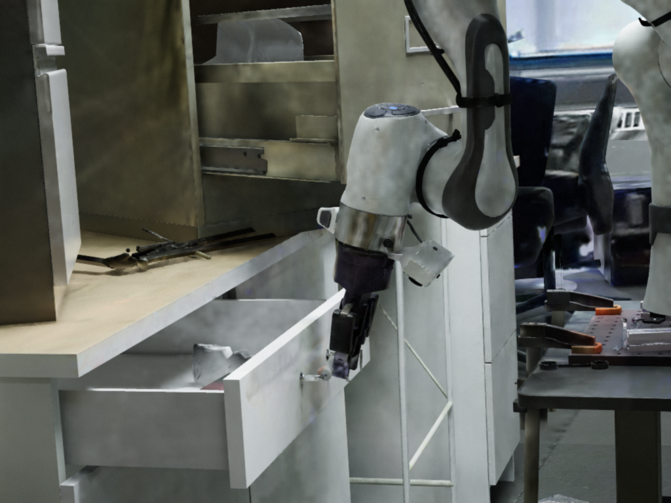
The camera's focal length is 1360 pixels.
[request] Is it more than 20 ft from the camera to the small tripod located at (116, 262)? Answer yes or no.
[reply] no
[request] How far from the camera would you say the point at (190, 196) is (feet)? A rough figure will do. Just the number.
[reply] 7
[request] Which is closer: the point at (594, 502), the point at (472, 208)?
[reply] point at (472, 208)
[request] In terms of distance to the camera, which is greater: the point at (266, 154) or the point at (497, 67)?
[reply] point at (266, 154)
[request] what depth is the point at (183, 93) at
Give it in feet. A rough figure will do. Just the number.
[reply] 7
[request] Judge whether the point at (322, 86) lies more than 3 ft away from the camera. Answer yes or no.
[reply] yes
